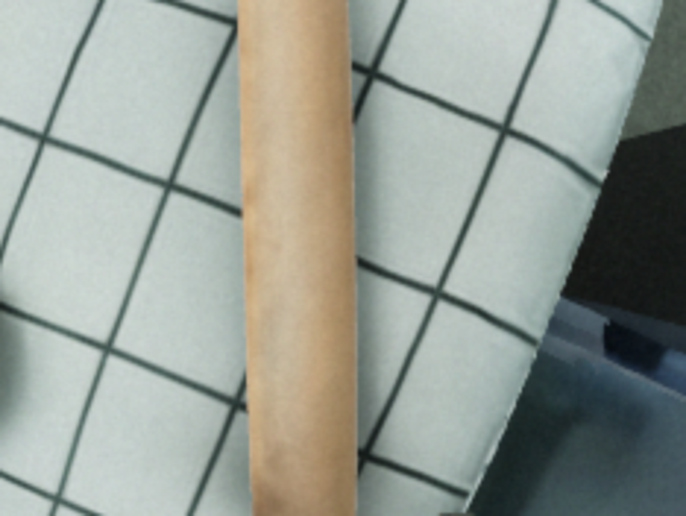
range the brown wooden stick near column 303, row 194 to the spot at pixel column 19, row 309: 3.4 in
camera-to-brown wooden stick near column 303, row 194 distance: 6.6 in
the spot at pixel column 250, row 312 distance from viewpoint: 6.9 in
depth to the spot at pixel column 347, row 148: 6.9 in
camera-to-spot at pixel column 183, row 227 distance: 7.5 in
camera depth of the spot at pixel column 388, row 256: 7.6 in
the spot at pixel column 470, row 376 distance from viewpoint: 7.7 in
